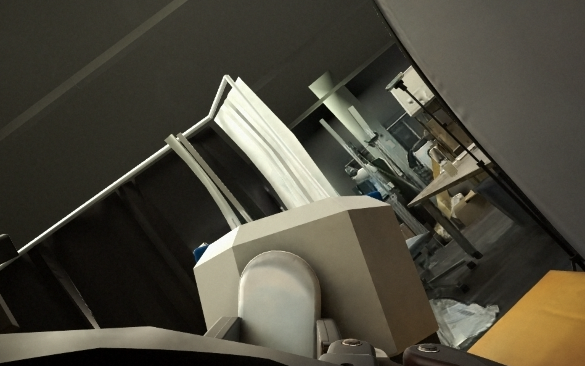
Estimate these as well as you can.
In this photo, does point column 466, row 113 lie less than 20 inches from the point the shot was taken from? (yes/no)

No

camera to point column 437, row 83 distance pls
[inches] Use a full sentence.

Point column 437, row 83 has a depth from the camera of 31.9 inches.

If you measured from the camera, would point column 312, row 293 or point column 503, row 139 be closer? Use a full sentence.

Point column 312, row 293 and point column 503, row 139 differ in depth, and the closer of them is point column 312, row 293.

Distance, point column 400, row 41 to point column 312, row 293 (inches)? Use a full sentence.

The 3D distance between point column 400, row 41 and point column 312, row 293 comes to 30.6 inches.

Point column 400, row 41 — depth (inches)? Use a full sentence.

Measured from the camera, point column 400, row 41 is 32.0 inches away.

